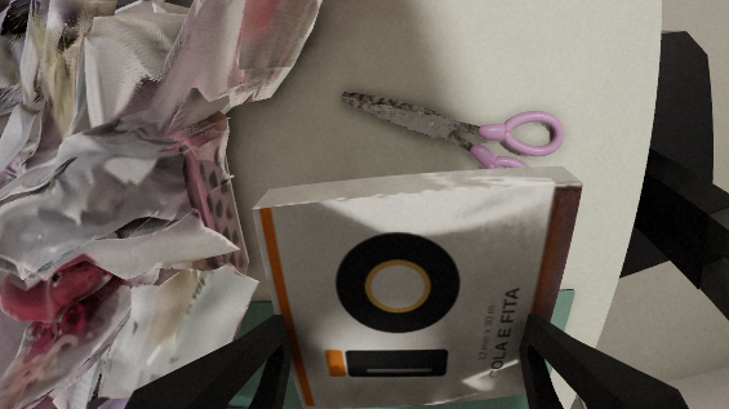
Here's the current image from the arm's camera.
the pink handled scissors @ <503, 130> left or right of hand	right
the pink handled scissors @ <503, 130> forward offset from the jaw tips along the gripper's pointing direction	0.125 metres
